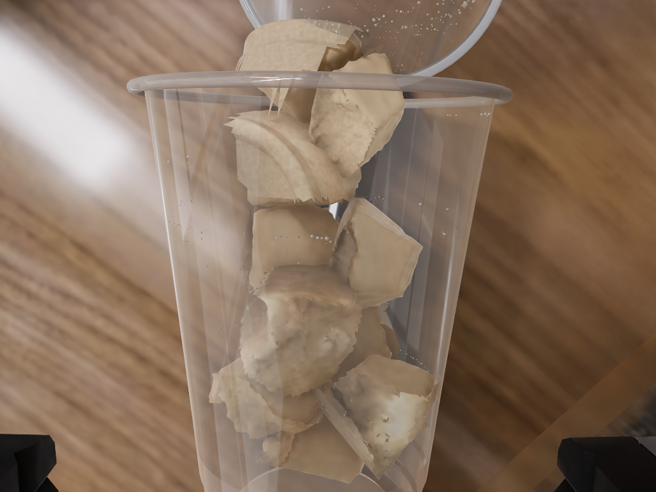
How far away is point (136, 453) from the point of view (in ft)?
0.657

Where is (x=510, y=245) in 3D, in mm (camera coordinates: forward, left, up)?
(200, -64, 0)

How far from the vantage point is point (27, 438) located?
0.265 ft

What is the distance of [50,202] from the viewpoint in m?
0.194

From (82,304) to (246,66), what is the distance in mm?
99

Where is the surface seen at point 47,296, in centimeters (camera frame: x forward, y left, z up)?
(19.6, 9.6, -1.7)

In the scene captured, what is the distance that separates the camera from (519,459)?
20.5cm

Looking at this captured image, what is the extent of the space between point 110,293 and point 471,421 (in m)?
0.134

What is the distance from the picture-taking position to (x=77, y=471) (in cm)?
20.0

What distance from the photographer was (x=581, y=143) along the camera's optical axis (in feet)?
0.650

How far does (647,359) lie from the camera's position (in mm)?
204

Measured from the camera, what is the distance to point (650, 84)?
0.648 ft

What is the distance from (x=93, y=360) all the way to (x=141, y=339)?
18 millimetres

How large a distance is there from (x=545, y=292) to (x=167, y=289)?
132mm
